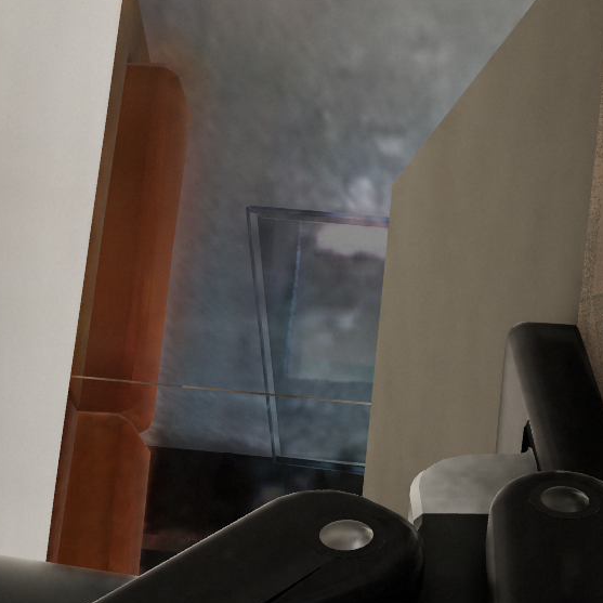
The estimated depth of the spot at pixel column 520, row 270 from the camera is 21 centimetres.
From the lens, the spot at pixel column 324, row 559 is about 12 centimetres away.
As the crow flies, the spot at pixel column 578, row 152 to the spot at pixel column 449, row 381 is 10 centimetres.
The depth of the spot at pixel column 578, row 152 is 18 centimetres.
